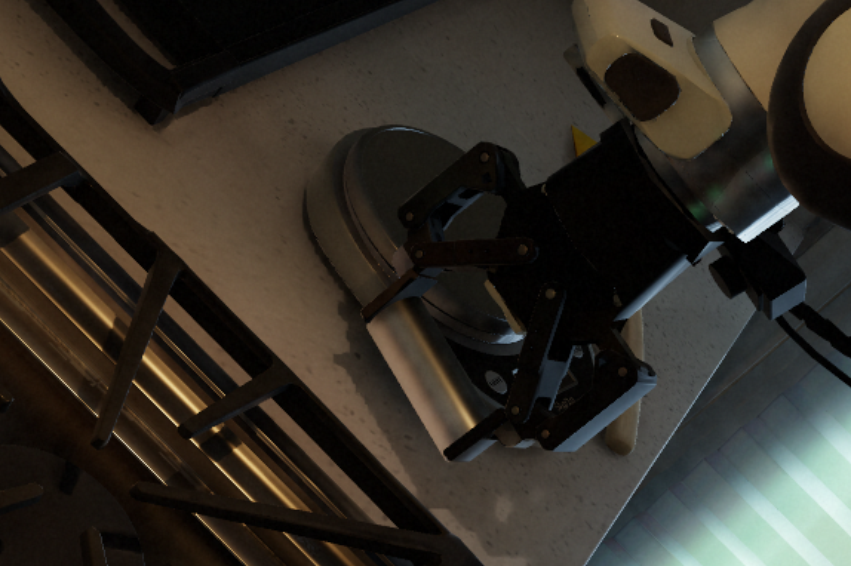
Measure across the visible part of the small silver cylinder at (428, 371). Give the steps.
True size ≈ 7.6 cm
Edge pixels: (388, 305), (465, 432)
Apparent size = √((465 − 388)² + (432 − 305)²) = 149 px
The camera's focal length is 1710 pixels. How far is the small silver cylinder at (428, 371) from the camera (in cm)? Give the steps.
Distance from the camera = focal length × true size ÷ apparent size = 1710 × 7.6 ÷ 149 = 87.2 cm
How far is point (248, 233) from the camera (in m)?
0.890
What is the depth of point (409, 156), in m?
0.959
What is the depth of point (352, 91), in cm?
104.3
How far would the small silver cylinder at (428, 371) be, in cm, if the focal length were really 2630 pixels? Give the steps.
Distance from the camera = focal length × true size ÷ apparent size = 2630 × 7.6 ÷ 149 = 134.1 cm
